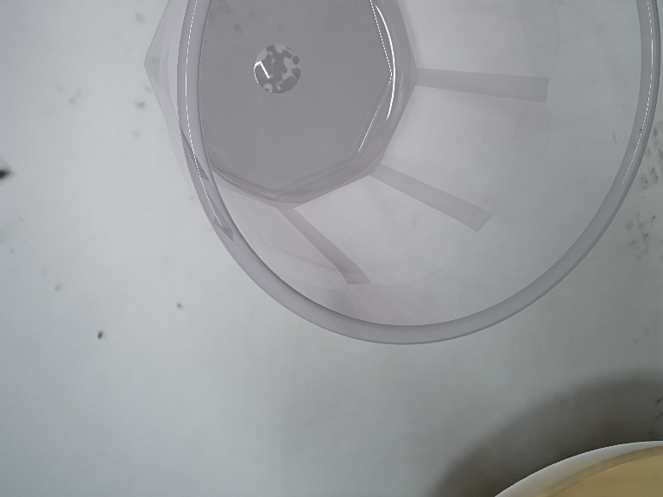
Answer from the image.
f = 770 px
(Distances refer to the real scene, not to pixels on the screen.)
1. Tell me how far it is between the spot at pixel 524,447 and the spot at pixel 176,383.
about 12.4cm
2. The spot at pixel 602,318 — depth?
about 26.0cm
3. Tell me how far into the scene the spot at pixel 42,416 sits, measured from the camera.
about 20.0cm
4. how far apart the spot at pixel 602,318 and the spot at pixel 249,384
about 12.3cm
5. Depth to the spot at pixel 524,447, please.
about 26.2cm
6. Distance from camera: which is greater, the spot at pixel 619,349 or the spot at pixel 176,383?
the spot at pixel 619,349
7. I want to know how far the spot at pixel 249,384 is from the camera.
about 21.9cm
8. What's the length of the vector from the spot at pixel 619,349 to the spot at pixel 140,304?
about 16.5cm
